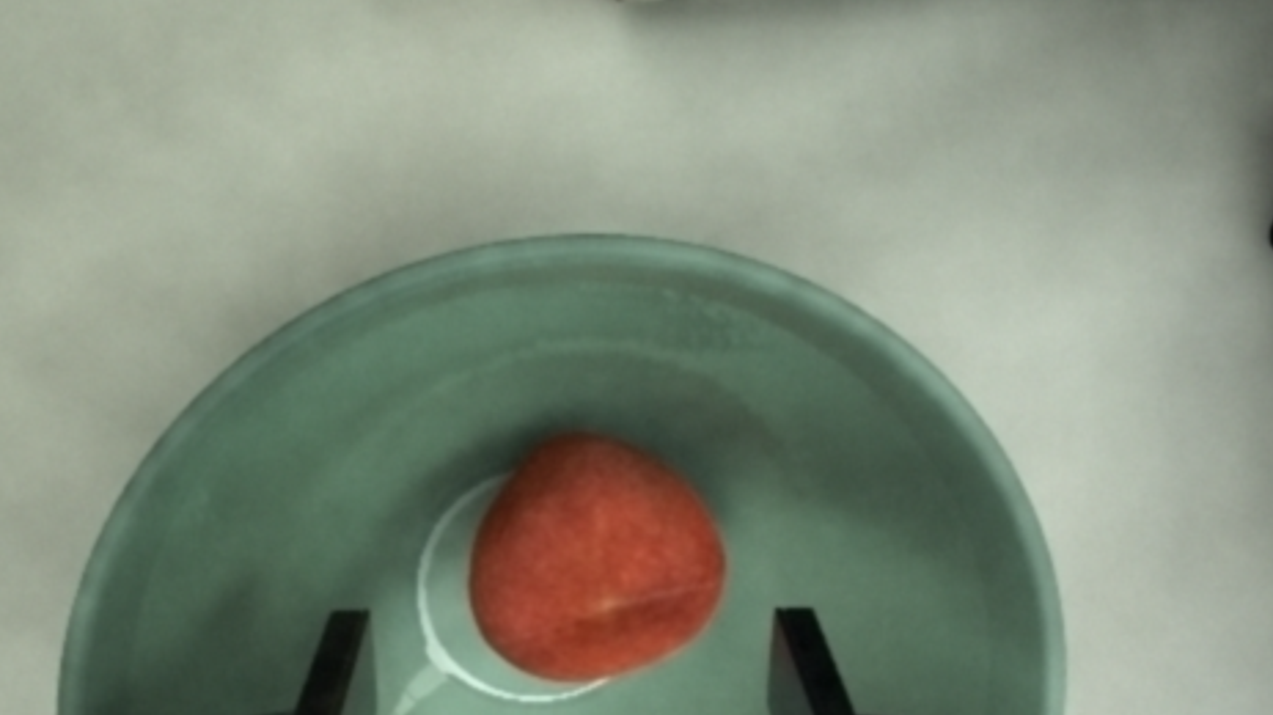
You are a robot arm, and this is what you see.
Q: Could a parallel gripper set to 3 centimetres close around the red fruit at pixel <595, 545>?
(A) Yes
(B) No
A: B
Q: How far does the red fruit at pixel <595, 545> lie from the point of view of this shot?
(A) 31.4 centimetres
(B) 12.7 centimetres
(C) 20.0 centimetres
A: C
